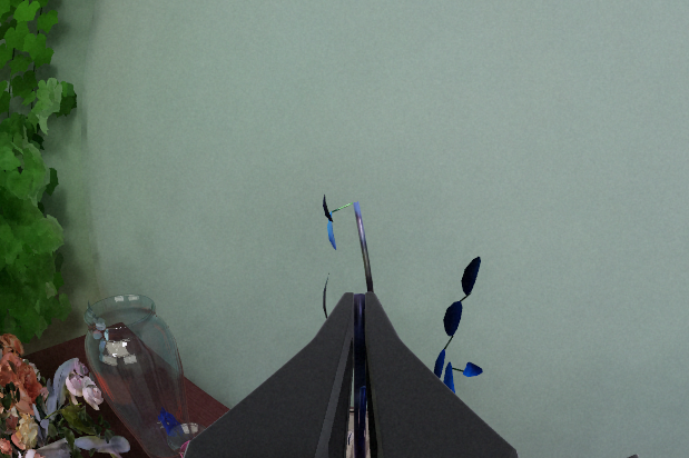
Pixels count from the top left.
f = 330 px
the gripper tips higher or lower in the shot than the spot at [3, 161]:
lower
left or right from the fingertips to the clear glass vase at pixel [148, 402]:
left
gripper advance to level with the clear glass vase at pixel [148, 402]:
3 cm
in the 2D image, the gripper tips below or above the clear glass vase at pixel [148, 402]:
above
